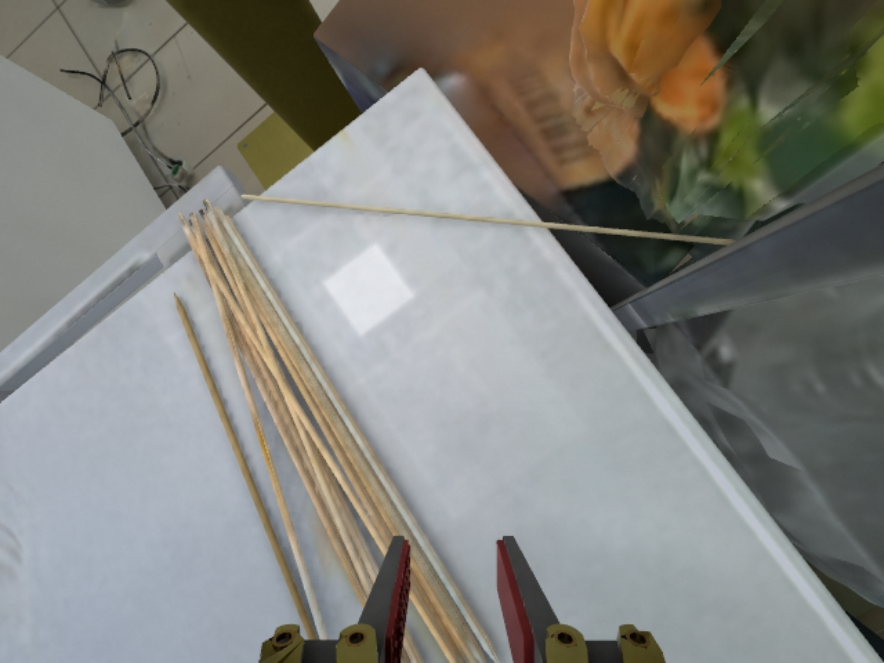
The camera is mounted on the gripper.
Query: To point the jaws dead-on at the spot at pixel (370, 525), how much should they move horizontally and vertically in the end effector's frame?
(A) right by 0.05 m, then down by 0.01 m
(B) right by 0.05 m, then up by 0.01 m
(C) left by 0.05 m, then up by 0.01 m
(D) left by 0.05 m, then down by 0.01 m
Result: (D)
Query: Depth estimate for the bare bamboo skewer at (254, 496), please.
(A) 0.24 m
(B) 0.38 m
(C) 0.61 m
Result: (A)
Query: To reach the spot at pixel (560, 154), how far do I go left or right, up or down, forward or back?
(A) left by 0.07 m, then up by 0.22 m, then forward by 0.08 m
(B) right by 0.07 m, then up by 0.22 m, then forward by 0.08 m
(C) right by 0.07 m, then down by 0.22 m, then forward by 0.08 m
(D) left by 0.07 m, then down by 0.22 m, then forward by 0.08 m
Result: (B)
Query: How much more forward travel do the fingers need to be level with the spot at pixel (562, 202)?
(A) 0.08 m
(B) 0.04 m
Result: (A)
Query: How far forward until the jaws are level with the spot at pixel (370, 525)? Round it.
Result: 0.06 m
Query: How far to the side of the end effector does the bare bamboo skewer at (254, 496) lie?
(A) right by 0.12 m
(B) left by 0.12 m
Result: (B)
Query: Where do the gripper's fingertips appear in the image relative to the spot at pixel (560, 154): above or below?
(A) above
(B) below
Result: (B)
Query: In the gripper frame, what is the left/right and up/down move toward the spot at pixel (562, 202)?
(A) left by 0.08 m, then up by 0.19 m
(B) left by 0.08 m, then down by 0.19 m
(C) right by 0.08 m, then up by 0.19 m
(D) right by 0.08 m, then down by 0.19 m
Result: (C)
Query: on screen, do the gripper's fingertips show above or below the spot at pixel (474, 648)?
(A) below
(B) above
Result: (B)
